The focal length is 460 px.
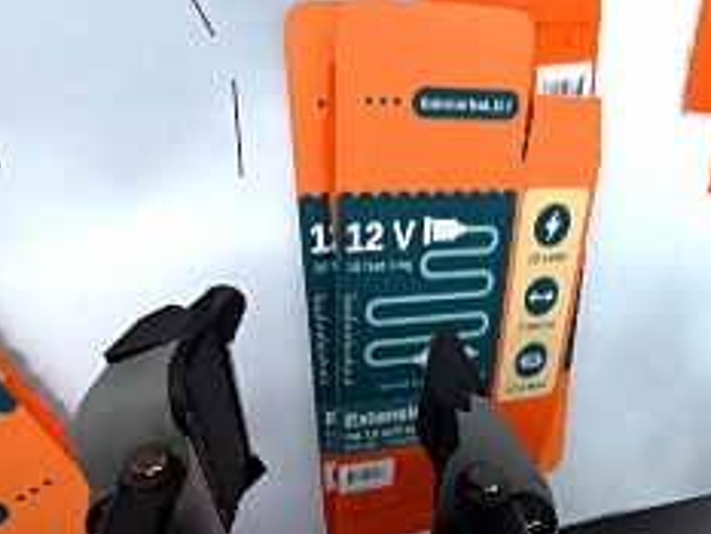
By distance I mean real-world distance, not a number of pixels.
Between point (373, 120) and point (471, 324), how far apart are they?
4.82 inches

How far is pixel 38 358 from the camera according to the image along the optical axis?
20.8 cm

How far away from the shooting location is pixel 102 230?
20.9 cm

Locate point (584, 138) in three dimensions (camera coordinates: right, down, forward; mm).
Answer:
(119, -61, 269)

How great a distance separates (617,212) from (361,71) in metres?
0.18

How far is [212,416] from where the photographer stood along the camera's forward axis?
3.64 inches

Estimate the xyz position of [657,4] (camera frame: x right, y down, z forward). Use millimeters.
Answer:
(155, -130, 280)

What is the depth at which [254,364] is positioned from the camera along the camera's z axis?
0.24 meters

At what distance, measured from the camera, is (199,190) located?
22.0 centimetres

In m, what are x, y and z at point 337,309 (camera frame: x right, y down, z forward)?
(-0.012, 0.027, 0.240)

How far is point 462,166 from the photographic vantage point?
9.77 inches

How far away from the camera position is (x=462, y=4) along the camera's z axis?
23.5cm

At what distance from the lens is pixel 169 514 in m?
0.06

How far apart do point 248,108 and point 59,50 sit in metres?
0.08

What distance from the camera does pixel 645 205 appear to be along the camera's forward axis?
0.30 m
